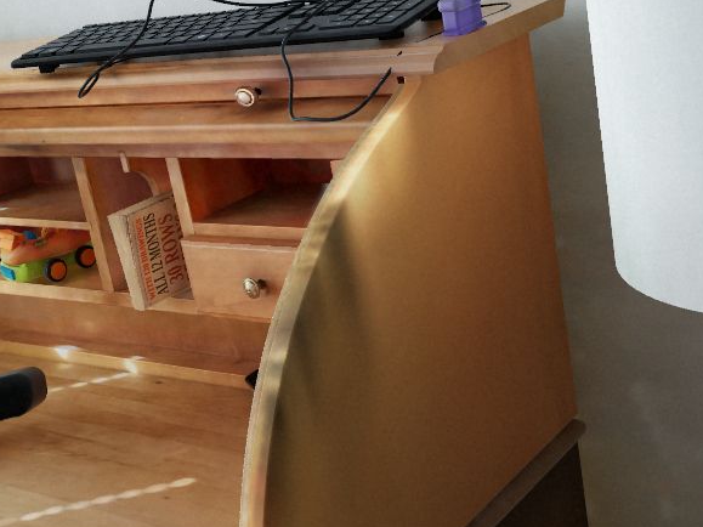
| the small purple block at x=458, y=18 depth from viewpoint | 1.0 metres |
| the point at x=232, y=107 camera depth | 1.1 metres |
| dist the small purple block at x=458, y=18 to the point at x=241, y=202 | 0.4 metres |
| farther of the point at x=328, y=22 and the point at x=241, y=202 | the point at x=241, y=202 |
| the point at x=572, y=453 z-depth | 1.3 metres |
